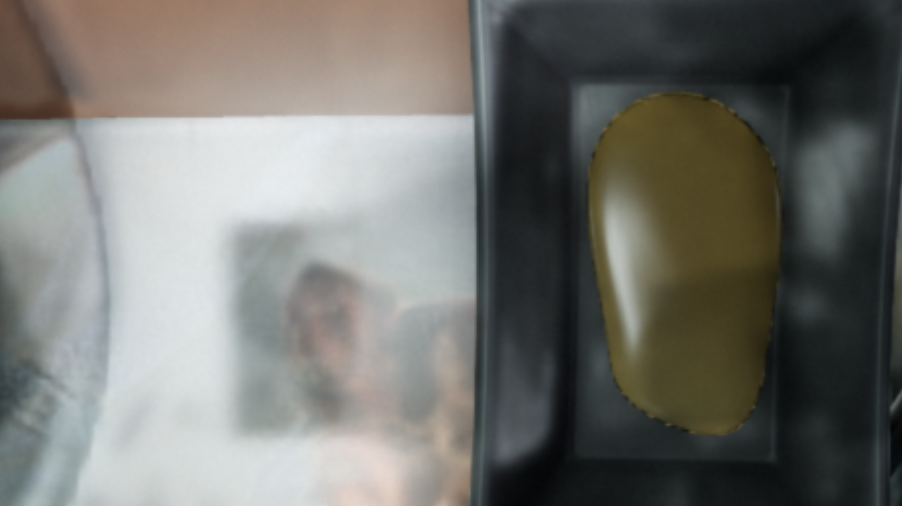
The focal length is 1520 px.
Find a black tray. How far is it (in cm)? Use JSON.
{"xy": [624, 199], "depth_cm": 24.6}
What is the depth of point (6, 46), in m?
0.262
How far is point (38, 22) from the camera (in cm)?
26.1
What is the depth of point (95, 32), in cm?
26.1
